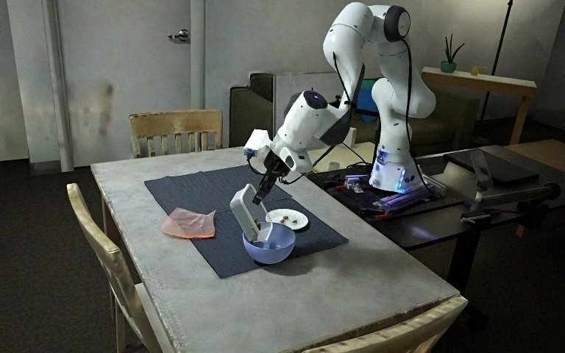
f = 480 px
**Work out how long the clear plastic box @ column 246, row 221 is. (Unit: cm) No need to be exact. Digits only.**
16

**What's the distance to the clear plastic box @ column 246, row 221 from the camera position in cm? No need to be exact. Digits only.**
131

